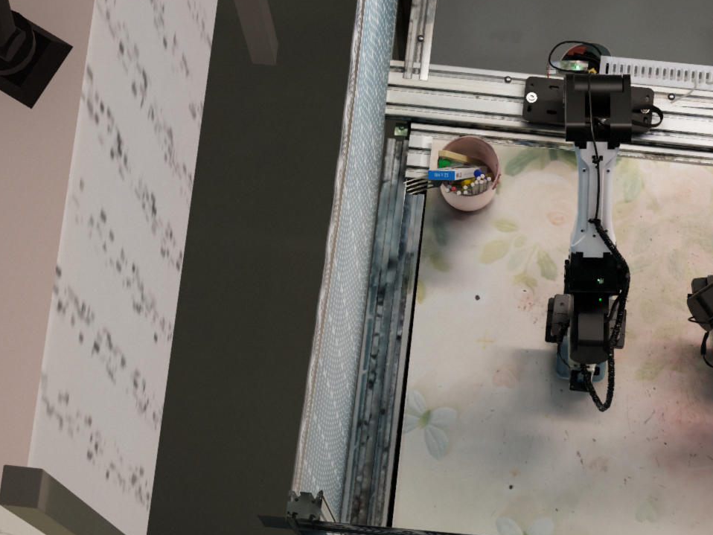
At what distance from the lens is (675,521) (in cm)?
364.8

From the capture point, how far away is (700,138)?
378.4 cm

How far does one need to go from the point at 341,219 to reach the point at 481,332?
78.7cm

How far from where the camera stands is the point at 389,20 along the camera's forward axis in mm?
3626

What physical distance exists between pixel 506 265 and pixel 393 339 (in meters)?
0.208

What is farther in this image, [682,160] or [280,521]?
[682,160]

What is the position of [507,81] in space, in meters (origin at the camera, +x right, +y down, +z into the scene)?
(0.237, -0.291, 3.805)

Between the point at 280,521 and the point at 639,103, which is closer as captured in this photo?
the point at 280,521

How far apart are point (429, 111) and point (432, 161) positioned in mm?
80

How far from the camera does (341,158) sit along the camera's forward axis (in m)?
2.869

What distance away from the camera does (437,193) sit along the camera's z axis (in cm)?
377.5

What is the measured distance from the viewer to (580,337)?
11.318 feet

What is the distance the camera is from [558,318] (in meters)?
3.598

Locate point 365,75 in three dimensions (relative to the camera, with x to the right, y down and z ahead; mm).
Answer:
(12, -249, 3159)

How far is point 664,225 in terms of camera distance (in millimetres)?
3747

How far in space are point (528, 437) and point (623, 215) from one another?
37.6 centimetres

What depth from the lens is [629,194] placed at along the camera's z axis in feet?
12.338

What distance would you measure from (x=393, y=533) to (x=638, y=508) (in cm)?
92.3

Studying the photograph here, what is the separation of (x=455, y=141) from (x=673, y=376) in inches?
19.14

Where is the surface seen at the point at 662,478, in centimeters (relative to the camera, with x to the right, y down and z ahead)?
(46.1, 31.8, 366.3)
